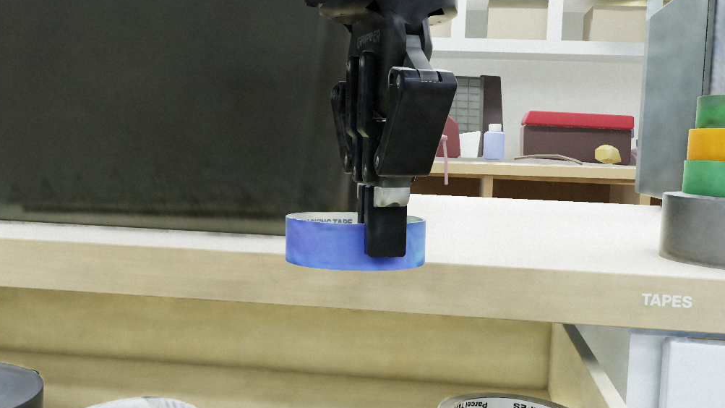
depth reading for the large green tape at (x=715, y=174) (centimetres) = 57.4
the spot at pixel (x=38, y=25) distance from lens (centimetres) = 64.9
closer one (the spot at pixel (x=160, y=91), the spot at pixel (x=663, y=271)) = spot at pixel (x=663, y=271)
